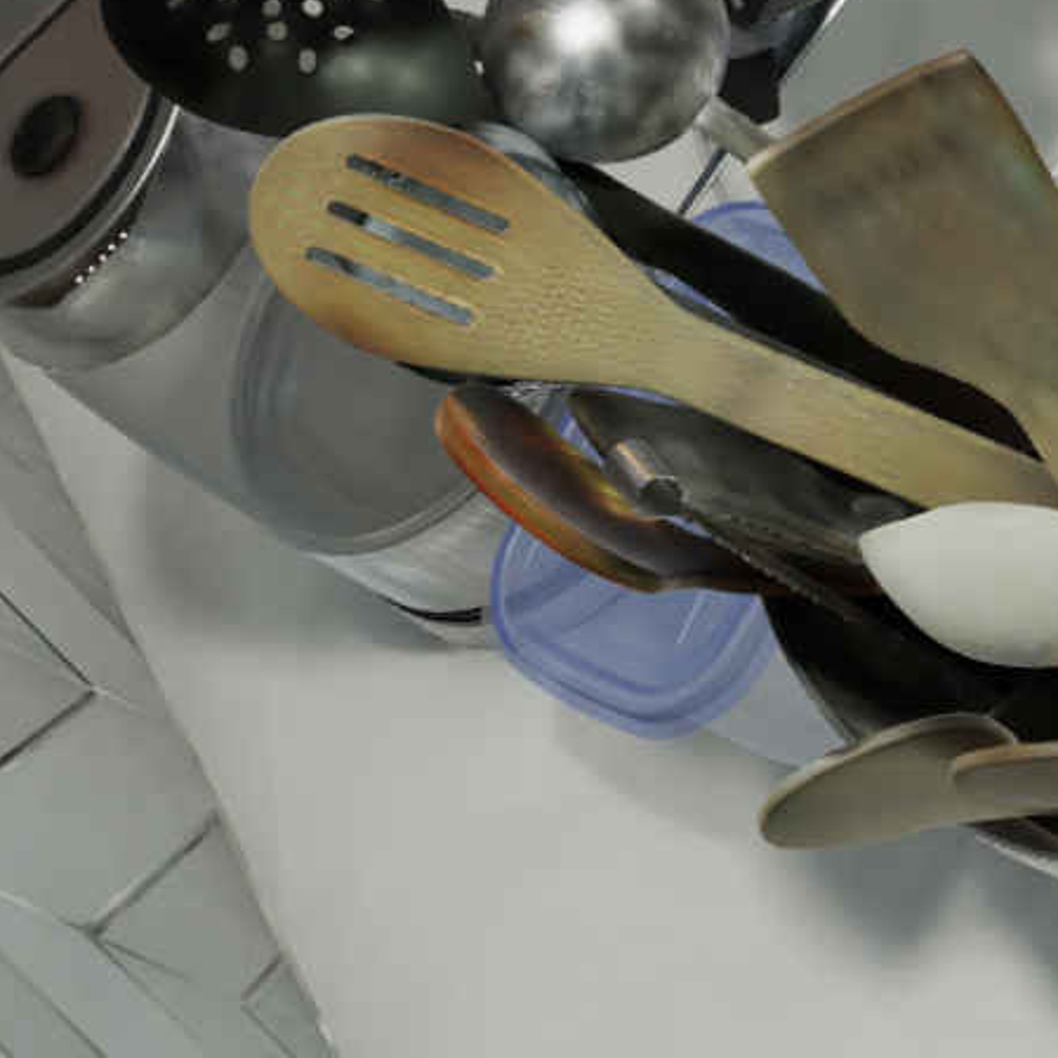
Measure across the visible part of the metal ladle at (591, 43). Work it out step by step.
Physical span ~ 6.6 cm
Edges: (480, 43), (729, 43)
Span in the image = 729 - 480 = 249 px
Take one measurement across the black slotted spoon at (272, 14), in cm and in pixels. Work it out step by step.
Physical span ~ 9.1 cm
Edges: (104, 21), (447, 7)
Span in the image = sqrt((447 - 104)**2 + (21 - 7)**2) = 343 px
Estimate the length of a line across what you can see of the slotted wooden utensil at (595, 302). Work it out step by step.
Physical span ~ 18.8 cm
Edges: (252, 188), (933, 415)
Span in the image = sqrt((933 - 252)**2 + (415 - 188)**2) = 718 px
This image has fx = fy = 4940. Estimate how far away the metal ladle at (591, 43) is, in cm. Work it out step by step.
Distance from the camera = focal length * physical span / span in the image = 4940 * 6.6 / 249 = 130.9 cm
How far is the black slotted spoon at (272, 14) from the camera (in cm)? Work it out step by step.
Distance from the camera = focal length * physical span / span in the image = 4940 * 9.1 / 343 = 131.1 cm
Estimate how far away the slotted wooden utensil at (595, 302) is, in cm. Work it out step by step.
Distance from the camera = focal length * physical span / span in the image = 4940 * 18.8 / 718 = 129.3 cm
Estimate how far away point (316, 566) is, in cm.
166.1
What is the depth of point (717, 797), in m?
1.500
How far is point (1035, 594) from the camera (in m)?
1.210
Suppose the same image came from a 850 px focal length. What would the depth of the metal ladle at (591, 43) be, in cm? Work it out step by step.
Distance from the camera = focal length * physical span / span in the image = 850 * 6.6 / 249 = 22.5 cm
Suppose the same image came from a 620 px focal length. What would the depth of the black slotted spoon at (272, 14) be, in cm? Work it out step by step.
Distance from the camera = focal length * physical span / span in the image = 620 * 9.1 / 343 = 16.4 cm
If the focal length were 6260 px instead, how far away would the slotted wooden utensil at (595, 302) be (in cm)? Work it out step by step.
Distance from the camera = focal length * physical span / span in the image = 6260 * 18.8 / 718 = 163.9 cm
